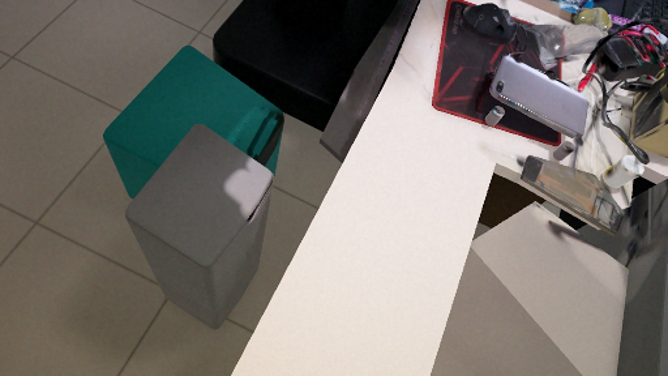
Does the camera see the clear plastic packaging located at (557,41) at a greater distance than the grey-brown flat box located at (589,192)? Yes.
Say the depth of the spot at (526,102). 0.691 meters.
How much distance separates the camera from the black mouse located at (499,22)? 0.780 meters.
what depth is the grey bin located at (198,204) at 0.785 meters.
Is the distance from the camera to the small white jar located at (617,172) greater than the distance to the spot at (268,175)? No.
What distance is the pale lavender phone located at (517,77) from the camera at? 0.710 meters.
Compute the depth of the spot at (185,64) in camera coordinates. 1.182 meters.
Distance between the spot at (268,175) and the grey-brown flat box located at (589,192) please 0.506 meters.
